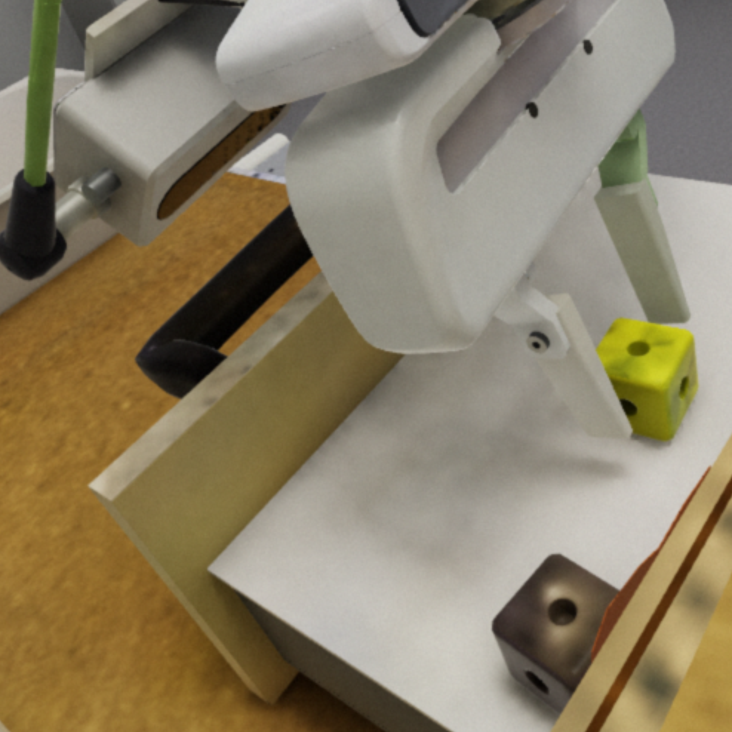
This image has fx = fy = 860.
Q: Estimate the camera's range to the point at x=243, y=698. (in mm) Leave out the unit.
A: 442
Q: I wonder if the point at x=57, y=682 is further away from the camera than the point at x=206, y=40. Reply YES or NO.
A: YES
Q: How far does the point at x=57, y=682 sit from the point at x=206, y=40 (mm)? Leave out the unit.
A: 352
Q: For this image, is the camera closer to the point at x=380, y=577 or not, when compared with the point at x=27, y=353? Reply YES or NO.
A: YES
